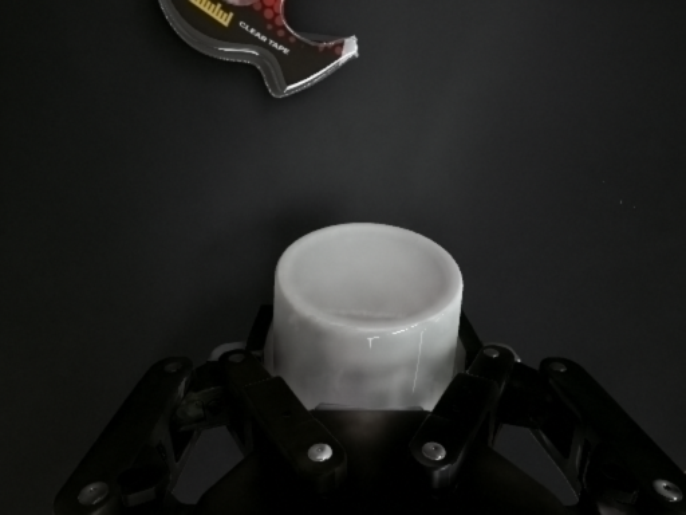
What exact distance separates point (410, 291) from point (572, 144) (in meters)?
0.180

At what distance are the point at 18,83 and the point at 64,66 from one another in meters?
0.020

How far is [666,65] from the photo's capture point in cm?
27.0

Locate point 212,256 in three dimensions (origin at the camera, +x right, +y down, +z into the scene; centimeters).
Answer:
(-6.8, 0.0, 23.2)

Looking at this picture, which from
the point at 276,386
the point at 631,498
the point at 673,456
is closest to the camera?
the point at 631,498

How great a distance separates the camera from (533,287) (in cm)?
29.3

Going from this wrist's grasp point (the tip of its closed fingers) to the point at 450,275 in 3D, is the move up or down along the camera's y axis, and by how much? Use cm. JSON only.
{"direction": "up", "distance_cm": 2.1}

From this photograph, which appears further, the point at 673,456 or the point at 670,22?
the point at 673,456

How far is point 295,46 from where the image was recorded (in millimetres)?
199

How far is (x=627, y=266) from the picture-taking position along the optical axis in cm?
30.9

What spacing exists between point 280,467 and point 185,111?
168 millimetres

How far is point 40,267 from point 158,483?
0.521 feet

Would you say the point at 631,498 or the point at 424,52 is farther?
the point at 424,52

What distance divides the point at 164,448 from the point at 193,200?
130mm

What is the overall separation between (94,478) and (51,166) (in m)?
0.155

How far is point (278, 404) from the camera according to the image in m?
0.119

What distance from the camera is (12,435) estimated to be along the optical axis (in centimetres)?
23.2

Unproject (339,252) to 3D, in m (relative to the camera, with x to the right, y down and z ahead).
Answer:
(-0.001, -0.002, 0.176)

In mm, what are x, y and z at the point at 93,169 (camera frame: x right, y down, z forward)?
(-115, -40, 206)

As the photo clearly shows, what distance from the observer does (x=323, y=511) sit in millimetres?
66

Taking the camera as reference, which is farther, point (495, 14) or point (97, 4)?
point (495, 14)

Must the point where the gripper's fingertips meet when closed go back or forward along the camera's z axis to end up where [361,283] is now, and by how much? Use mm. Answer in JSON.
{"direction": "back", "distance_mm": 42}

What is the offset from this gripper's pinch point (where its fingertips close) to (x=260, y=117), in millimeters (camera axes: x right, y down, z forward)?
(-48, -96, 17)

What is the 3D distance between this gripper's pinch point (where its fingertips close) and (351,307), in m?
0.055

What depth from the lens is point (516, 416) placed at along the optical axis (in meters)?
0.146

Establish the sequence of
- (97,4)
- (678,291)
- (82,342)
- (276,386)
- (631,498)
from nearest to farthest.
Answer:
1. (631,498)
2. (276,386)
3. (97,4)
4. (82,342)
5. (678,291)

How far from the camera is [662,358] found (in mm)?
346
